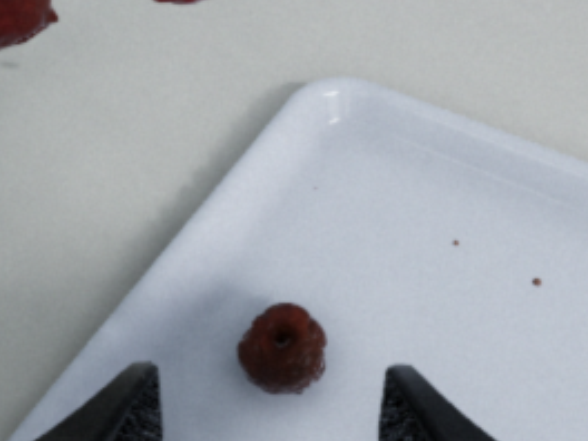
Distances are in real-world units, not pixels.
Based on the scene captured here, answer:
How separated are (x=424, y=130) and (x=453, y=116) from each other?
0.041ft

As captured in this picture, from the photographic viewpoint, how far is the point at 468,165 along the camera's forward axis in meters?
0.228

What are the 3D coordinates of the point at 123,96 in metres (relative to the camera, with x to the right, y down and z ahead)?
(-0.079, -0.056, 0.256)

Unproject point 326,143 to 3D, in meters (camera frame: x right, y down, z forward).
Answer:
(0.014, -0.032, 0.238)

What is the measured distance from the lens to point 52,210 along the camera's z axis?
215 millimetres

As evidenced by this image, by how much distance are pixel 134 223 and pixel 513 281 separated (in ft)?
0.481

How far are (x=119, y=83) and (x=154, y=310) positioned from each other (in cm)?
13.3

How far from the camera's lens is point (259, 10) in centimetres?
30.0

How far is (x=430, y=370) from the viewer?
0.575ft

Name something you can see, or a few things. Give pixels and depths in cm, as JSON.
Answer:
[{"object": "dark red date", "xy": [277, 353], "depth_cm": 15.4}]

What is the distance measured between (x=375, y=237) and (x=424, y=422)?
0.386 feet

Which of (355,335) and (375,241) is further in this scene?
(375,241)

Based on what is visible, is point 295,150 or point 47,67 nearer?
point 295,150

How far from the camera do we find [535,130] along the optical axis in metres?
0.250

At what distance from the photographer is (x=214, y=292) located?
19.1 centimetres

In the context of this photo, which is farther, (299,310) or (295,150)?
(295,150)

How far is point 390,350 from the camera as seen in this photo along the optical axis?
17.9cm

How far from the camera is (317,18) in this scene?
0.973 ft
